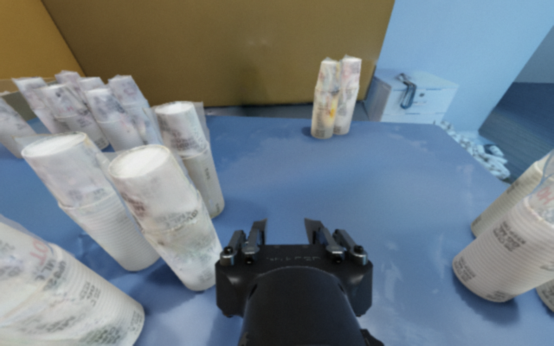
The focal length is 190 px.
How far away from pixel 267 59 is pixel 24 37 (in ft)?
3.98

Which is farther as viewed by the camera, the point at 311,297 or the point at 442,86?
the point at 442,86

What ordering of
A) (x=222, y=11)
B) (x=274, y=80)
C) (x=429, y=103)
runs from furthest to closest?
(x=429, y=103) → (x=274, y=80) → (x=222, y=11)

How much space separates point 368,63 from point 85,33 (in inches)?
66.88

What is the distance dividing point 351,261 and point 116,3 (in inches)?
62.38

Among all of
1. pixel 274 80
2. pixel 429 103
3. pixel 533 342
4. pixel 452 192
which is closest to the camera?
pixel 533 342

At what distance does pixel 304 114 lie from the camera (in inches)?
52.30

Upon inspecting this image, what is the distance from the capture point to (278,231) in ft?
0.96

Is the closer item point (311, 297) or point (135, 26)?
point (311, 297)

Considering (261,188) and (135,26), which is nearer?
(261,188)

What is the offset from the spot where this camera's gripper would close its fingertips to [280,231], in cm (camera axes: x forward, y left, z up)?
(6.2, 0.6, -3.2)

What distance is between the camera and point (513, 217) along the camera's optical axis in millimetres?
184

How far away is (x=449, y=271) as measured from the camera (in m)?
0.25

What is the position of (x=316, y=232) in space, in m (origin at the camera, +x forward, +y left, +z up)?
(0.165, -0.033, -0.050)

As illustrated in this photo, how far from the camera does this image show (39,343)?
0.13 metres

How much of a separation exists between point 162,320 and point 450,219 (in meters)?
0.42

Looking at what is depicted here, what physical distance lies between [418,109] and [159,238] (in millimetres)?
1849

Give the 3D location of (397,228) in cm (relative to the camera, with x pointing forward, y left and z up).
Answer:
(29.5, -18.3, -8.4)

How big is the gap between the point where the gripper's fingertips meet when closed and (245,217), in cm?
10.4

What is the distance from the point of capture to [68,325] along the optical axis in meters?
0.14

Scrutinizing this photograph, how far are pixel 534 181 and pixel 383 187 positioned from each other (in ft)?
0.56

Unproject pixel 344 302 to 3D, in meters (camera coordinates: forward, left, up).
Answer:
(0.076, -0.026, -0.050)

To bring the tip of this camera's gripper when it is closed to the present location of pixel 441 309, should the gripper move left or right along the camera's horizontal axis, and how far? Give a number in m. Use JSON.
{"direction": "right", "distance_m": 0.171}

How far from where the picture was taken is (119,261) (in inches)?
9.26

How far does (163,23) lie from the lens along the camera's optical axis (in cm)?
109.3

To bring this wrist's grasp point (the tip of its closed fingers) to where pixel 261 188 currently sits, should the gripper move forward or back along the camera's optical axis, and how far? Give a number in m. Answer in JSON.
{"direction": "forward", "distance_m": 0.134}

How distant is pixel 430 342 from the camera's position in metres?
0.19
